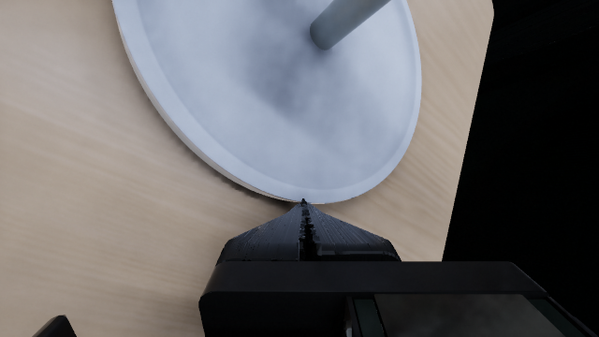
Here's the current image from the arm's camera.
(1) Tell me: the spot at pixel x=278, y=213 or the spot at pixel x=578, y=218, which is nearer the camera?
Solution: the spot at pixel x=278, y=213
(2) Depth estimate for the spot at pixel x=154, y=307, please.
Solution: 10.3 centimeters
(3) Give me the range from the camera to the spot at pixel x=305, y=180.
Solution: 13.2 centimeters
(4) So which is further, the spot at pixel x=106, y=267 or the spot at pixel x=591, y=35?
Solution: the spot at pixel x=591, y=35
(5) Find the real distance, not the image one, between the spot at pixel x=58, y=247 and the spot at pixel x=305, y=180.
Solution: 10.8 centimeters
(6) Let me know the depth of the spot at pixel x=58, y=247.
Solution: 8.9 centimeters
